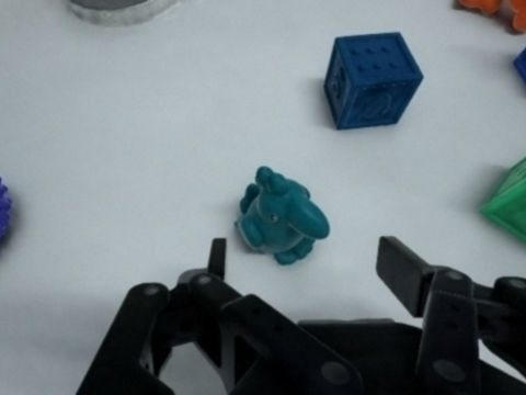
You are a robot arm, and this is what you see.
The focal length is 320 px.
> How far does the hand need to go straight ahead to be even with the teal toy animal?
approximately 1.4cm
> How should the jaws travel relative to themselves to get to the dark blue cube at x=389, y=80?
8.2cm to the right, 8.9cm up, 9.4cm forward
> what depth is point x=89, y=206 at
approximately 26.0cm
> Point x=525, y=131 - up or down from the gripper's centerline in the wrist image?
up
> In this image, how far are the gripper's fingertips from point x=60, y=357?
approximately 17.4cm
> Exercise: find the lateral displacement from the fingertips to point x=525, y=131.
21.9cm to the right
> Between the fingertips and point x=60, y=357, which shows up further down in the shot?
point x=60, y=357
